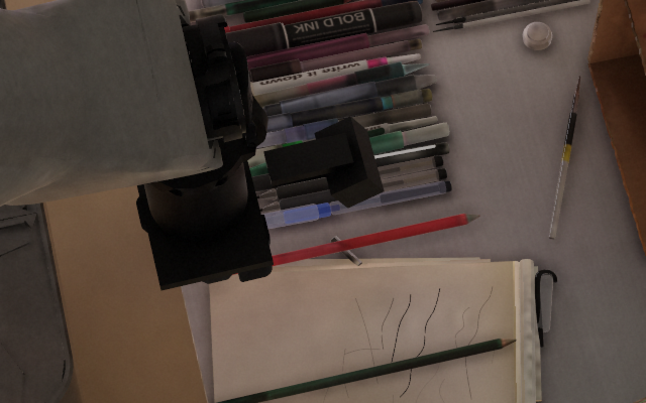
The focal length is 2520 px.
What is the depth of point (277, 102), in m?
1.62
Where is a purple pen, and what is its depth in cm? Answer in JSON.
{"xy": [292, 54], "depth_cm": 163.3}
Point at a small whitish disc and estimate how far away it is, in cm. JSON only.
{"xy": [536, 38], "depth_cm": 163.4}
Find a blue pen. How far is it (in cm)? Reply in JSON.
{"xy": [413, 192], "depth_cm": 158.0}
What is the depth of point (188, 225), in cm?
140.8
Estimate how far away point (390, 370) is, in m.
1.52
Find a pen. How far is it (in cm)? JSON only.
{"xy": [302, 115], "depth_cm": 160.7}
